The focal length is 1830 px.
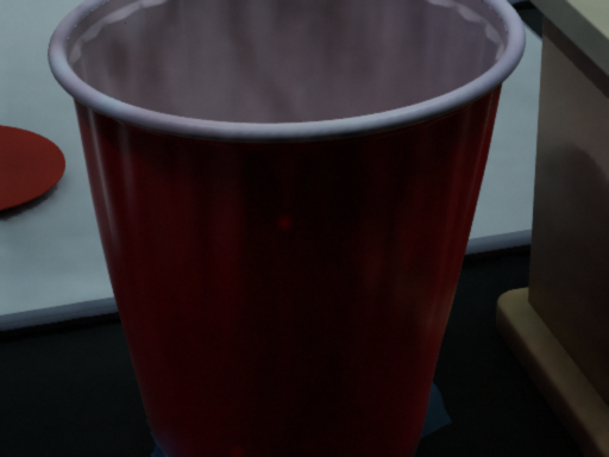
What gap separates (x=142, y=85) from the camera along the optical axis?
1.404ft

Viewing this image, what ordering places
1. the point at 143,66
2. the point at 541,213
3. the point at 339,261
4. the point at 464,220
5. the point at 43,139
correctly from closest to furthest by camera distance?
the point at 339,261 → the point at 464,220 → the point at 143,66 → the point at 541,213 → the point at 43,139

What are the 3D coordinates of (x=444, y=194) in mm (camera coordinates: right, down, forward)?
(29, -7, 377)

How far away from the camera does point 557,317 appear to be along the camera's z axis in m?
0.467

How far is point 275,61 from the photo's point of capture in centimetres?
44.2

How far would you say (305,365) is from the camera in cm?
38.7

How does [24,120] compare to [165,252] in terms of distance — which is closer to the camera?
[165,252]

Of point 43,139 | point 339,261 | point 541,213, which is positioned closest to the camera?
point 339,261

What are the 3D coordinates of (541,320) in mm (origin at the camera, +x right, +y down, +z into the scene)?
(62, 24, 478)

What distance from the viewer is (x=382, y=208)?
36.9cm

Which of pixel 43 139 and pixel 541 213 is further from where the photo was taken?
pixel 43 139

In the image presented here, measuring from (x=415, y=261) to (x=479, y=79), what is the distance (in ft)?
0.138

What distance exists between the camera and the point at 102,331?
49.6cm

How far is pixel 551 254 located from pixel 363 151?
0.398 feet

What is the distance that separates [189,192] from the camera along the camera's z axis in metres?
0.365

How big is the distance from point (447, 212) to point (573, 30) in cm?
5.9

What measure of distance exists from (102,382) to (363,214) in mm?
132

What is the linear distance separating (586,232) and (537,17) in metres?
0.263

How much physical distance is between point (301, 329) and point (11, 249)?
0.544 feet

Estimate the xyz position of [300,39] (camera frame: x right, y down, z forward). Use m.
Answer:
(-0.001, -0.045, 0.439)

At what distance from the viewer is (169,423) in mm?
411

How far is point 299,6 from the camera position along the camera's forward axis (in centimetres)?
43.6

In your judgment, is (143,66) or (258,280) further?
(143,66)
